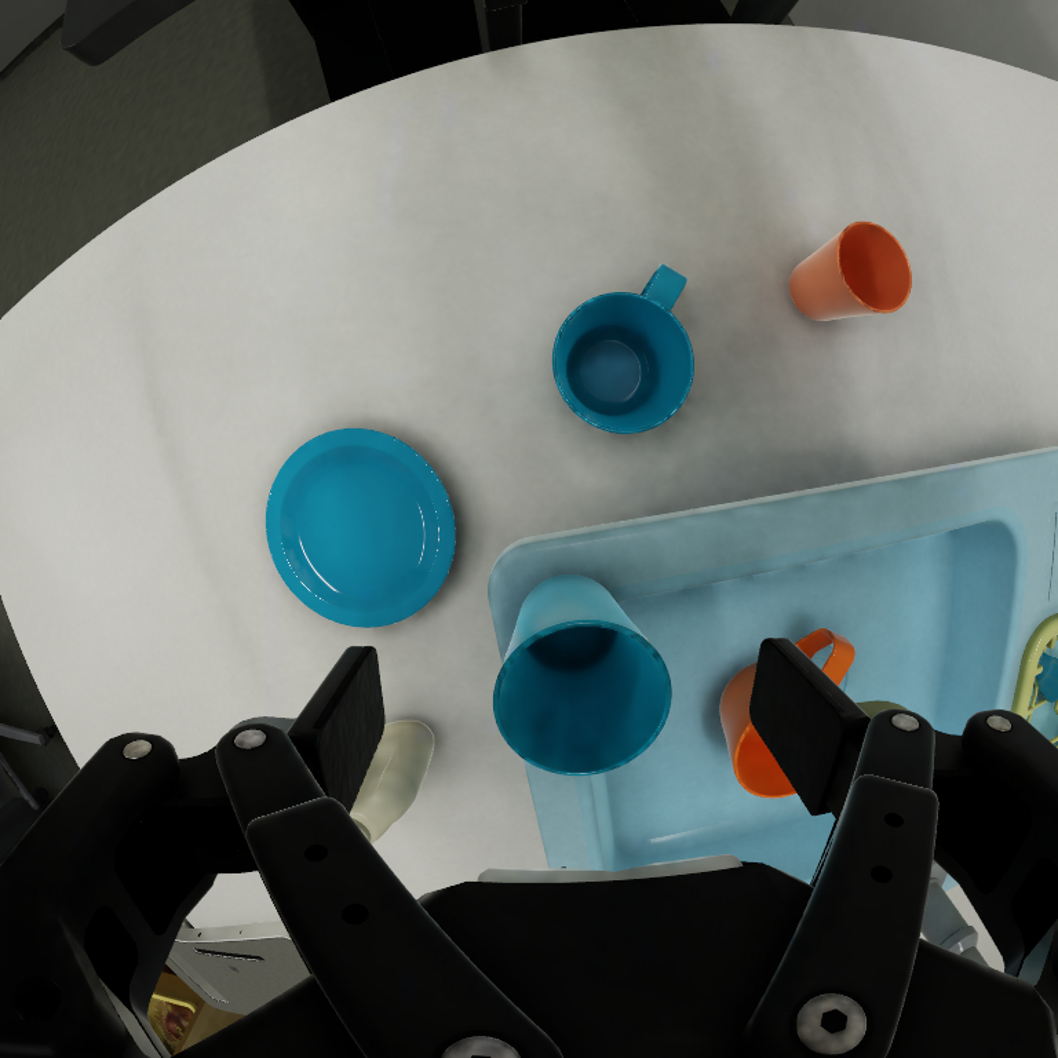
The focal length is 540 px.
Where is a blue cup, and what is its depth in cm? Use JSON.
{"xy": [562, 701], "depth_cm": 15.0}
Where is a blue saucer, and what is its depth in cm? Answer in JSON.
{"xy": [339, 524], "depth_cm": 25.0}
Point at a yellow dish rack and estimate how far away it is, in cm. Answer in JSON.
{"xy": [1043, 630], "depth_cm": 16.8}
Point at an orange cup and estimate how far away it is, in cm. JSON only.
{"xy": [867, 270], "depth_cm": 19.8}
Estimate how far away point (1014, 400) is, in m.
0.23
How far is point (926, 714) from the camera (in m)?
0.23
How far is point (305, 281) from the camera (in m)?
0.23
